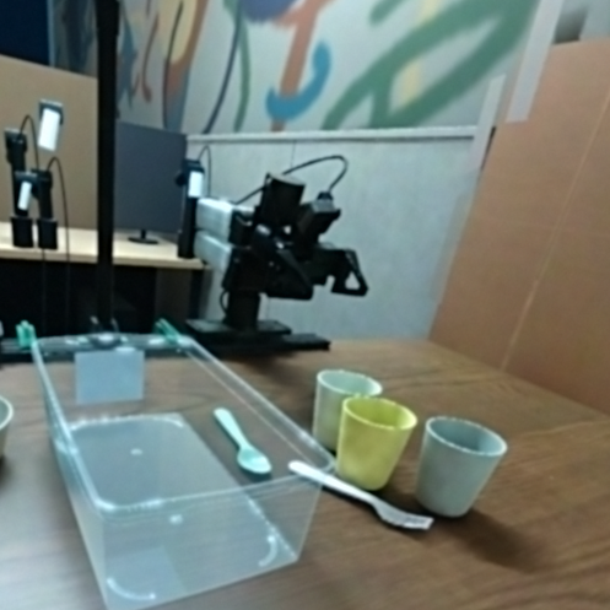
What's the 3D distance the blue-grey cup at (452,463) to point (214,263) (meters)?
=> approximately 0.632 m
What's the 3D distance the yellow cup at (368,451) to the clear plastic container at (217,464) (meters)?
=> approximately 0.161 m
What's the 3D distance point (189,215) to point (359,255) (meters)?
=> approximately 0.624 m
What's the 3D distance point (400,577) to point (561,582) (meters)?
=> approximately 0.155 m
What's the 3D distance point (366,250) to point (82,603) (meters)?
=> approximately 1.290 m
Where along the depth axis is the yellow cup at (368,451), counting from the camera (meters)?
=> approximately 0.467 m
